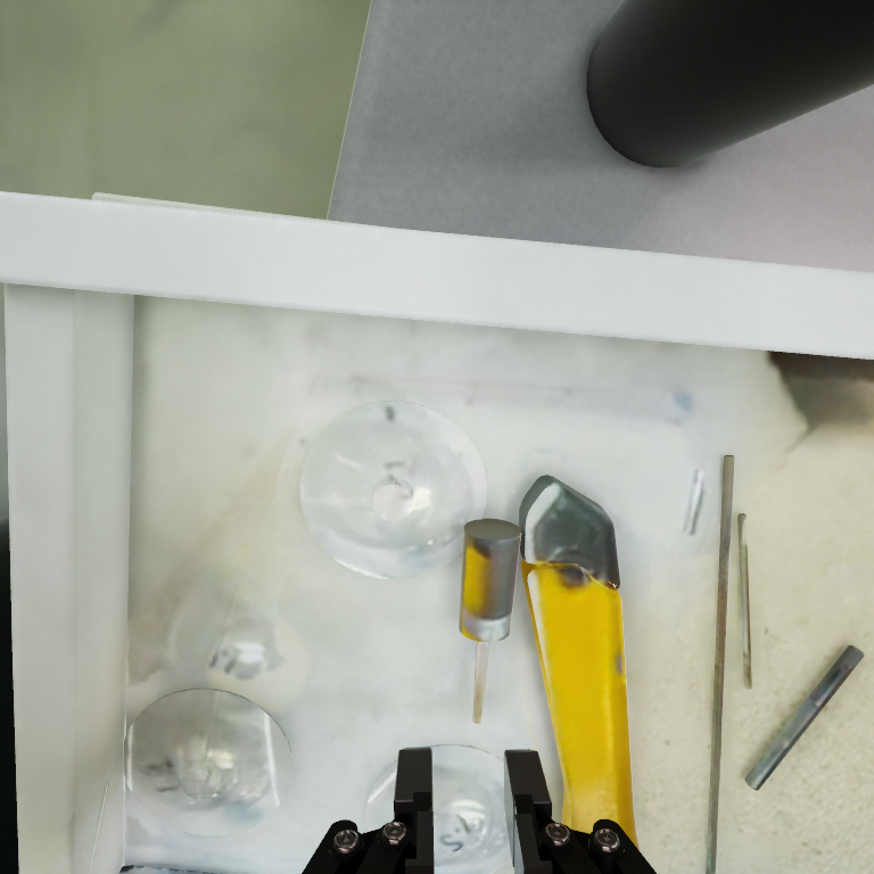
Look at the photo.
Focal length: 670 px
* **finger alignment to the spot at (x=782, y=370) (millimetres; positive means left and up):** [-83, 97]
* **finger alignment to the yellow paint brush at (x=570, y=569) (millimetres; count left and up as positive):** [-28, 46]
* **finger alignment to the short dark grey rod at (x=831, y=683) (millimetres; positive means left and up):** [-105, 8]
* **finger alignment to the thin rod at (x=744, y=541) (millimetres; count left and up as positive):** [-77, 51]
* **finger alignment to the small cylinder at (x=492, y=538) (millimetres; positive means left and up):** [-6, 57]
